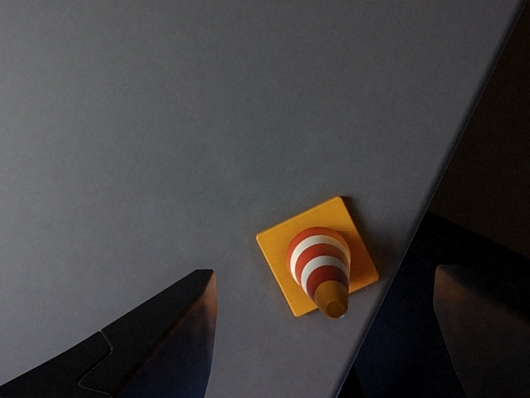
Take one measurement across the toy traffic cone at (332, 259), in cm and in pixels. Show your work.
Actual size ≈ 2.8 cm
Opposite edges: (279, 285), (364, 244)
Apparent size = sqrt((364 - 279)^2 + (285 - 244)^2) = 94 px
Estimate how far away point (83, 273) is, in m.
0.147
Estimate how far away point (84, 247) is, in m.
0.145
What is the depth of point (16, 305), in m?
0.148
